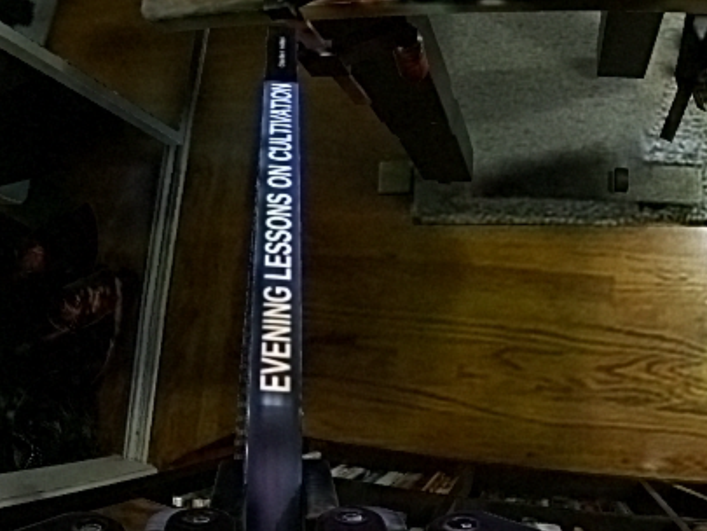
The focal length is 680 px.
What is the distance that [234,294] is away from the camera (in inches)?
61.04

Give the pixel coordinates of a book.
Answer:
[280, 226]

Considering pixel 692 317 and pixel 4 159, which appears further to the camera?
pixel 4 159

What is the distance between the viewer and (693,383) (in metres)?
1.264

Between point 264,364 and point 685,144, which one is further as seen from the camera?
point 685,144

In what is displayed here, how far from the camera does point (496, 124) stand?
1.435 m

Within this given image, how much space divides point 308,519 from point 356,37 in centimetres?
51.0

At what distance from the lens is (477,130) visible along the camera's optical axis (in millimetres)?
1445

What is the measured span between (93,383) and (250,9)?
132.6 centimetres

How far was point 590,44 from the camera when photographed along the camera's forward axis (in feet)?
4.600

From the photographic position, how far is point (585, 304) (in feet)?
4.419

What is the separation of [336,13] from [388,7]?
0.150 ft

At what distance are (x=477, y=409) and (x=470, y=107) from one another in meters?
0.644

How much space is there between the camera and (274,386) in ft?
0.499

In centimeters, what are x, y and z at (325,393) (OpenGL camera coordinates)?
(-5.8, -27.8, -146.2)

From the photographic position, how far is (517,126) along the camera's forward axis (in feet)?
4.668

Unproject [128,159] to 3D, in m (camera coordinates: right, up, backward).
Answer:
(-0.581, 0.274, -1.683)

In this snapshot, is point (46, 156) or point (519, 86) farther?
point (46, 156)
